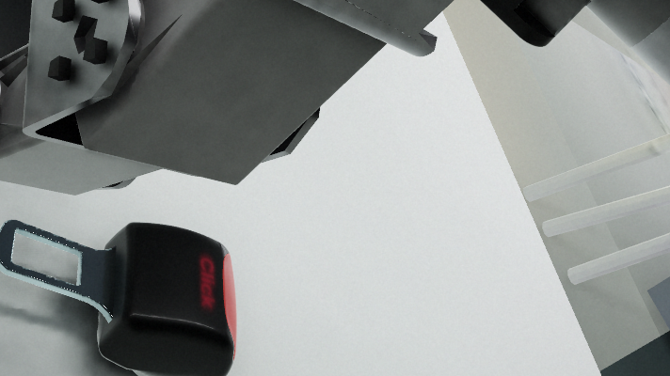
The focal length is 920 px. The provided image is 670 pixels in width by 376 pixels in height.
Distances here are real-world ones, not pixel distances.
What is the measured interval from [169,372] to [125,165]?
0.500ft

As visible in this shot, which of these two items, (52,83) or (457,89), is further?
(457,89)

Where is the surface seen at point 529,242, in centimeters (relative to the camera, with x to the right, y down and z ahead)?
(12.3, 3.5, 58.3)

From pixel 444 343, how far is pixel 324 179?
10.2 cm

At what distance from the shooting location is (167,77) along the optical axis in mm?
136

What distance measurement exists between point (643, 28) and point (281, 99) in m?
0.078

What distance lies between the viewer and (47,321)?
11.96 inches

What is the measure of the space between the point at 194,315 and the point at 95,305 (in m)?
0.033

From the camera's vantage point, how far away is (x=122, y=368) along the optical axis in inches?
12.31

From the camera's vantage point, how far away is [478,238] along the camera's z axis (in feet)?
1.776

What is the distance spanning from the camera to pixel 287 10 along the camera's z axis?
0.133 metres

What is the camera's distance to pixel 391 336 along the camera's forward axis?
1.400ft

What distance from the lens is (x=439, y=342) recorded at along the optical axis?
450 millimetres

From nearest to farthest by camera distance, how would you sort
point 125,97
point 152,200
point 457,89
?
point 125,97, point 152,200, point 457,89

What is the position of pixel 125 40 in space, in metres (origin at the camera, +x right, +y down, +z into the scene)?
(-0.030, -0.021, 0.133)

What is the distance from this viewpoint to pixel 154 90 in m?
0.138

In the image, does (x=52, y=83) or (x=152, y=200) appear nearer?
(x=52, y=83)
